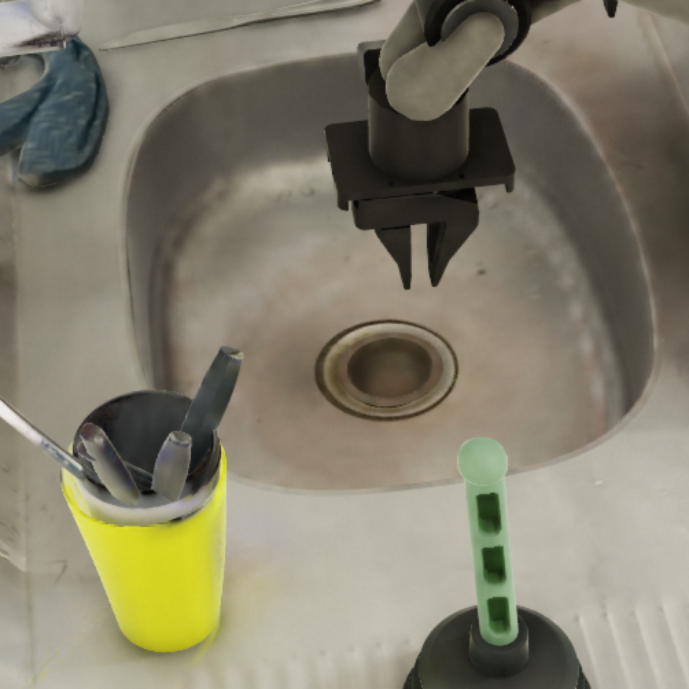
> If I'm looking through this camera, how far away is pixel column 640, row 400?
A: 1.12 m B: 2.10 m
A
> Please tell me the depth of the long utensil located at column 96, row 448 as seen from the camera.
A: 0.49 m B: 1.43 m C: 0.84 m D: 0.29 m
C
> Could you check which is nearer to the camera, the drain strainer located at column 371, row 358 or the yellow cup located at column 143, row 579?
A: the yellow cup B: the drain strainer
A
